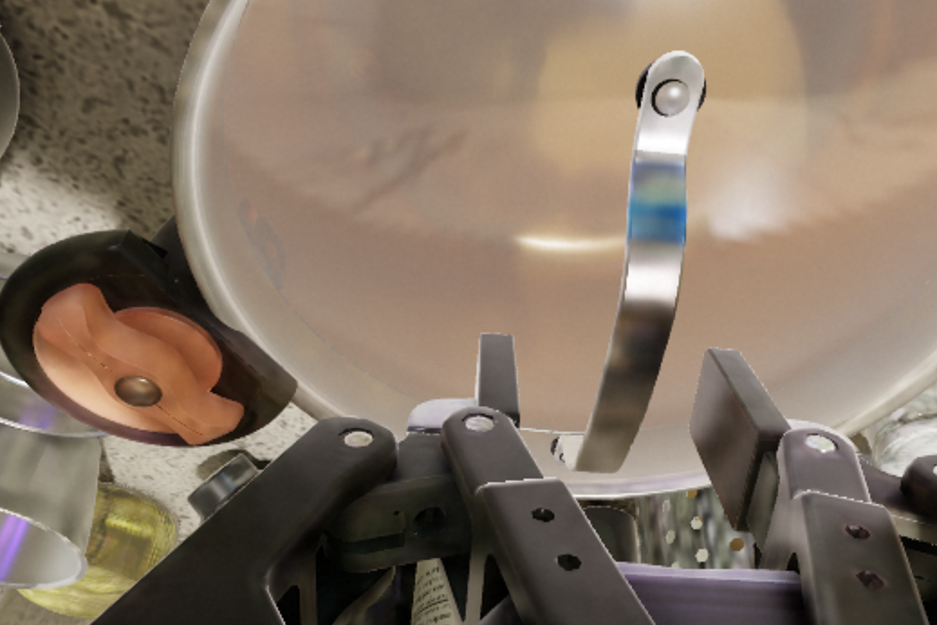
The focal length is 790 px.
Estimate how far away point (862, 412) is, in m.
0.260
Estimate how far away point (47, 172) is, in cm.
36.2
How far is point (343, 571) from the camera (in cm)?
12.3
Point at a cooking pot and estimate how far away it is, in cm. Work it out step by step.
Position in the image: (156, 335)
Edge pixels: (57, 242), (206, 445)
Size in the image = √((206 - 57)² + (445 - 242)²) = 252 px
Actual size ≈ 7.3 cm
Depth = focal length · actual size / size in the image = 790 · 7.3 / 252 = 22.9 cm
